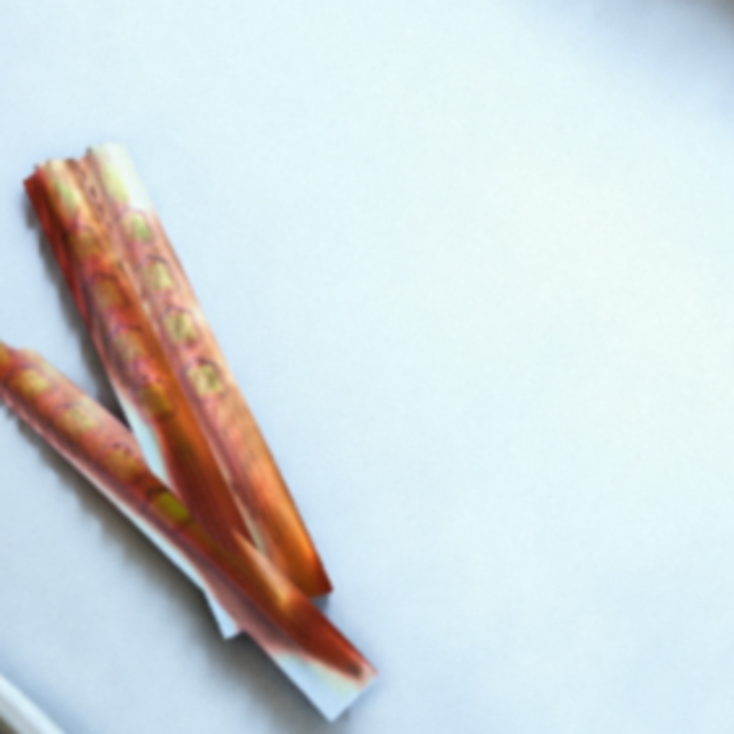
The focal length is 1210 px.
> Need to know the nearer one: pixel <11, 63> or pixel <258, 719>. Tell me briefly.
Going with pixel <258, 719>.
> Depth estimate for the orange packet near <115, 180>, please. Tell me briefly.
The camera is 518 millimetres from the orange packet near <115, 180>.
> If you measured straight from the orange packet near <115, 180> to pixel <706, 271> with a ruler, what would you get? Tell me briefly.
approx 257 millimetres
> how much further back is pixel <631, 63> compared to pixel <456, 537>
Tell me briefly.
The gap is 113 millimetres.
